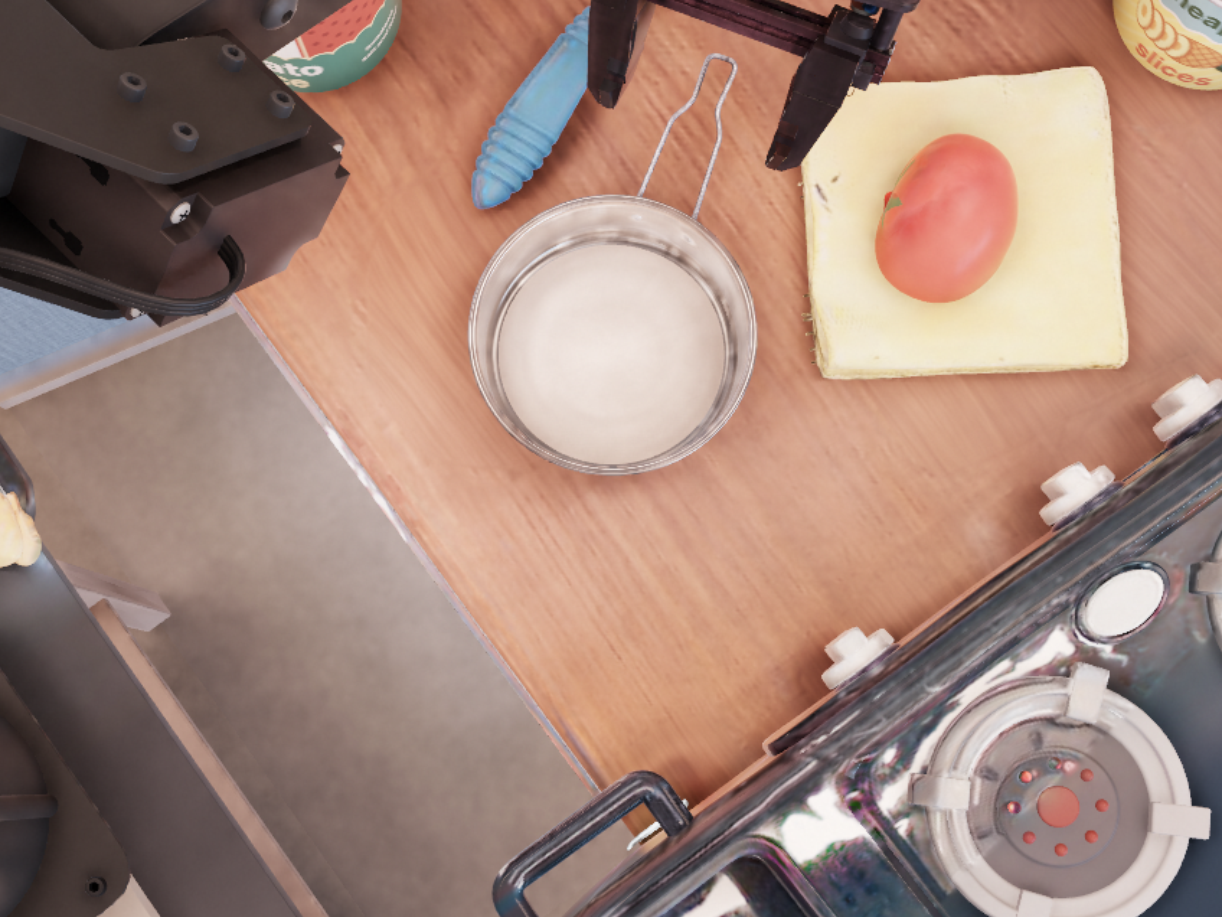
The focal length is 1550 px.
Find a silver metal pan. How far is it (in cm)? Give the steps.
Position in the image: (654, 362)
Edges: (578, 199), (747, 385)
Size in pixels = sqrt((747 - 578)^2 + (385 - 199)^2) = 251 px
Real size: about 8.7 cm
Distance from the camera = focal length * real size / size in pixels = 1550 * 8.7 / 251 = 53.7 cm
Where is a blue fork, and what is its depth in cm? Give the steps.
Position in the image: (542, 88)
Edges: (514, 94), (564, 128)
Size in pixels = sqrt((564 - 514)^2 + (128 - 94)^2) = 60 px
Real size: about 2.1 cm
Distance from the camera = focal length * real size / size in pixels = 1550 * 2.1 / 60 = 54.2 cm
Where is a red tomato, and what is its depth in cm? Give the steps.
Position in the image: (973, 214)
Edges: (909, 296), (987, 141)
Size in pixels = sqrt((987 - 909)^2 + (296 - 141)^2) = 174 px
Real size: about 5.7 cm
Distance from the camera = focal length * real size / size in pixels = 1550 * 5.7 / 174 = 50.8 cm
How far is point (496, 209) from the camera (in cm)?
56.2
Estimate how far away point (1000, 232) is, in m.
0.522
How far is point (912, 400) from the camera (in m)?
0.544
